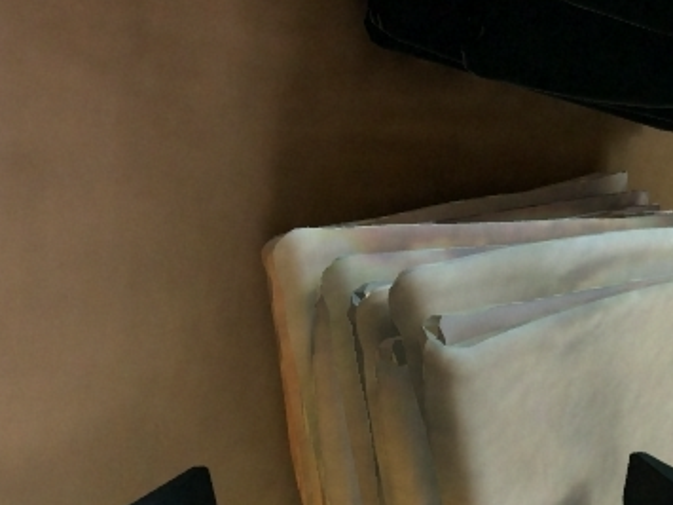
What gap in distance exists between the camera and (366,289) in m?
0.108

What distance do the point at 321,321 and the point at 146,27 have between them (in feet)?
0.350

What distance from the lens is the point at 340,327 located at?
0.111 meters

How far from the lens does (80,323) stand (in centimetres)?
18.3

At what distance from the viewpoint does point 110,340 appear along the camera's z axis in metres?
0.188

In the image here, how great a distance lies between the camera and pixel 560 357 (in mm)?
94

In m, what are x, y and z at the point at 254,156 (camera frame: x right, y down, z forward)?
(-0.024, -0.030, 0.189)

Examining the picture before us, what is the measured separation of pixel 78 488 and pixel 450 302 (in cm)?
17.1

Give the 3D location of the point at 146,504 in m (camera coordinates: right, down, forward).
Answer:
(-0.031, 0.043, 0.092)

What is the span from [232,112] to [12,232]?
72 mm

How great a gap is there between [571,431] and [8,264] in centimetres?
16.3

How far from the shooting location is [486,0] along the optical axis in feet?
0.441

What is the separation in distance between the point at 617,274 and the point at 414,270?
0.057 metres

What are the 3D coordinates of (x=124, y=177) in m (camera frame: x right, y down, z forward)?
(-0.061, -0.021, 0.177)

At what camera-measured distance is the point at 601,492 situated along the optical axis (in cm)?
10.3

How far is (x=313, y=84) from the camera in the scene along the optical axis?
0.190 meters

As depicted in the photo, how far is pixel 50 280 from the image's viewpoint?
0.177 meters
